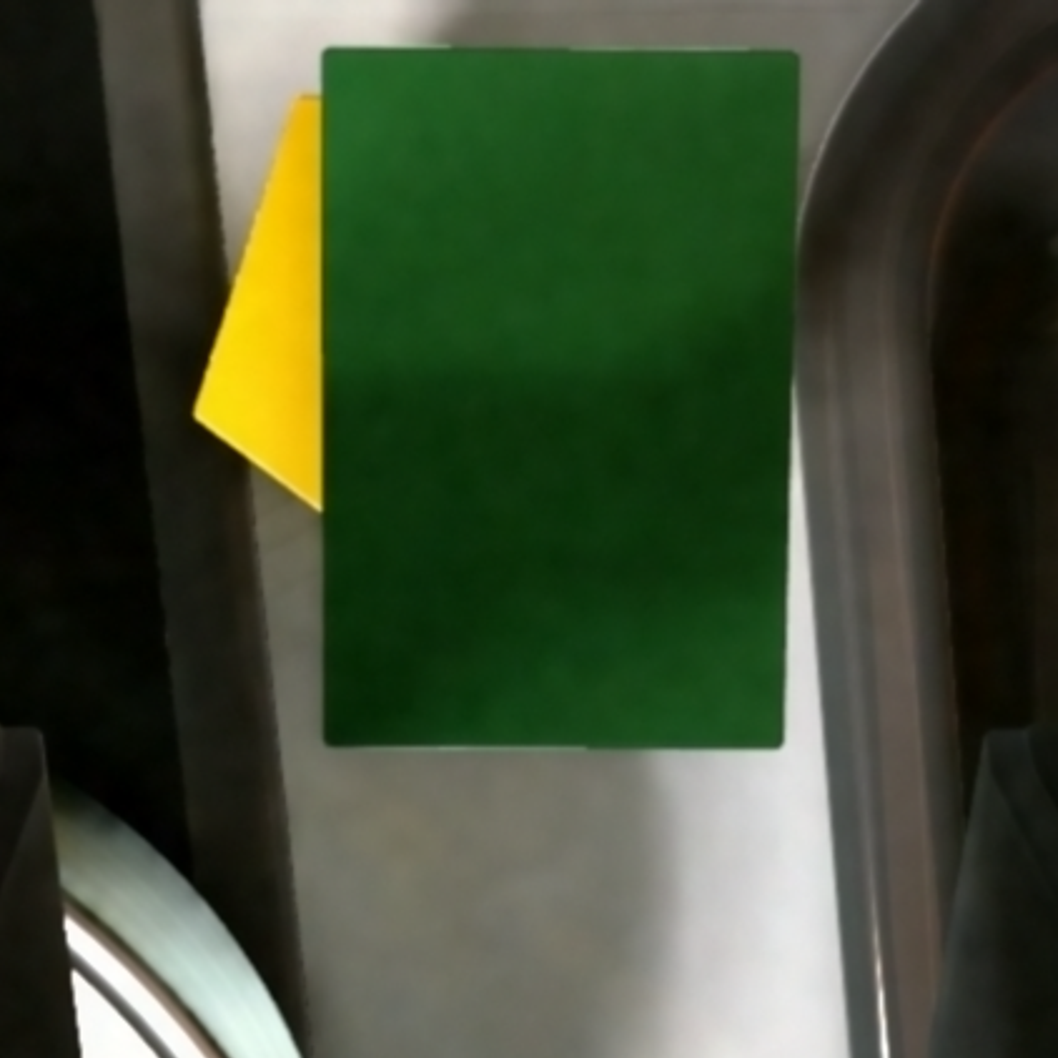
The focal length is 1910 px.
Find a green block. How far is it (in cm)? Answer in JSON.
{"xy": [472, 277], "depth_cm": 10.2}
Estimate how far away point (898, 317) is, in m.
0.17
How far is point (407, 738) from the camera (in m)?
0.10
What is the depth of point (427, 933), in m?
0.18
